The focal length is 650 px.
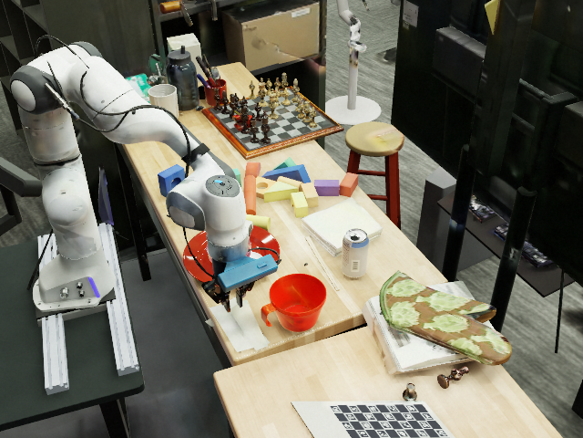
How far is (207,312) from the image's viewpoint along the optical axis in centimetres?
162.6

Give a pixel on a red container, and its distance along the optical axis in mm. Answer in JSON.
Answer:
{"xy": [294, 299], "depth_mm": 1601}

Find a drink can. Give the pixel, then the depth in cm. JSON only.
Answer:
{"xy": [357, 258], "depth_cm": 163.5}

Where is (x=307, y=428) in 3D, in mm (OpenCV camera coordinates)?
(32, 425, 1330)

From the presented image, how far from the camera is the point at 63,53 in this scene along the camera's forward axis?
4.554ft

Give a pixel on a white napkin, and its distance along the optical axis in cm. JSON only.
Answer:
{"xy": [250, 333], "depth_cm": 152.5}

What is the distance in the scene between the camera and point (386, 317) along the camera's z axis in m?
1.479

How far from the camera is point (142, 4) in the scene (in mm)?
2776

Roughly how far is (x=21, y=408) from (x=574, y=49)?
1618mm

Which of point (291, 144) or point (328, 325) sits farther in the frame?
point (291, 144)

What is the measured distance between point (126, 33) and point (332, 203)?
4.607ft

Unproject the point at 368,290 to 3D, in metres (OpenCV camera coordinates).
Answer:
(0.194, 0.180, 1.648)

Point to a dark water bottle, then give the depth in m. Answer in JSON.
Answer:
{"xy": [187, 77], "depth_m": 2.332}

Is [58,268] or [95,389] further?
[58,268]

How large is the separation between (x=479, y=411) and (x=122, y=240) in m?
2.356

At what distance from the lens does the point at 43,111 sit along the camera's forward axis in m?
1.362

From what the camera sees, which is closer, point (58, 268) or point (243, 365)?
point (243, 365)

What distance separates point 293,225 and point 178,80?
805 mm

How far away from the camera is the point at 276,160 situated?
214.0cm

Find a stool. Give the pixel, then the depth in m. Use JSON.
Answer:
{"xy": [377, 143], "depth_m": 2.659}

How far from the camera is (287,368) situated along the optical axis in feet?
4.779

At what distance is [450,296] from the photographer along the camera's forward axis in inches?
59.91
